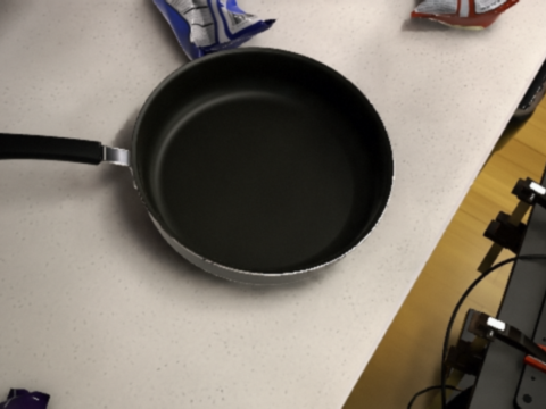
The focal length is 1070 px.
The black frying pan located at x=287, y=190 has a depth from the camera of one thousand one hundred sixty-nine millimetres.
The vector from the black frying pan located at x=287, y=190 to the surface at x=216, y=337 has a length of one hundred ninety millimetres.
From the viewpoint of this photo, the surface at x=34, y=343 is one thousand fifty-four millimetres away.
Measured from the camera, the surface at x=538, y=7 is one thousand three hundred forty-eight millimetres away.
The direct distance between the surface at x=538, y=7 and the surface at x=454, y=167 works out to two hundred seventy-nine millimetres.
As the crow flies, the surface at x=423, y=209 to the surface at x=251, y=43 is two hundred eighty-seven millimetres.
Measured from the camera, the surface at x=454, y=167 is one thousand two hundred fifteen millimetres away.
